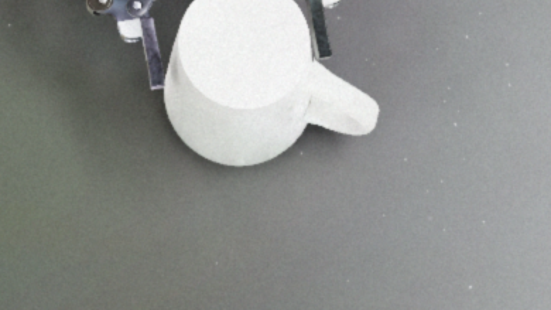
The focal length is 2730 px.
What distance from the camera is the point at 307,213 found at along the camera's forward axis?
1550 millimetres

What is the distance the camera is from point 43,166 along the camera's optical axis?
1.548 metres

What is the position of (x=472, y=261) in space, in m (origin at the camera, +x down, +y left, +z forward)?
(0.060, -0.112, 1.549)

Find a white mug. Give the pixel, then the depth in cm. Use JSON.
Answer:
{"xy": [238, 92], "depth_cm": 143.3}

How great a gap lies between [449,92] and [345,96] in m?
0.105

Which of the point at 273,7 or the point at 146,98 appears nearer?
the point at 273,7

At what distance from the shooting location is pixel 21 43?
156.2 centimetres

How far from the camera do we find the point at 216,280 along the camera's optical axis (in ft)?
5.052

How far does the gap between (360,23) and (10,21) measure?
20.1 cm

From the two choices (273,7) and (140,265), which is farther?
(140,265)

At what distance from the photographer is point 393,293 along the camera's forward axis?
1.543 metres

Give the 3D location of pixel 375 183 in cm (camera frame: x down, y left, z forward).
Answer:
(1.6, -5.7, 155.5)

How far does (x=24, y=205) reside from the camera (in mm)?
1543

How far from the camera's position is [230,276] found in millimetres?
1541

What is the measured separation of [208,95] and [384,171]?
0.536 feet

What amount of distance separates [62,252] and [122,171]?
0.057 meters

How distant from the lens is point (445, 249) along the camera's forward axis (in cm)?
154.9

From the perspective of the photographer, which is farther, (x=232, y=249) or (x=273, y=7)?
(x=232, y=249)
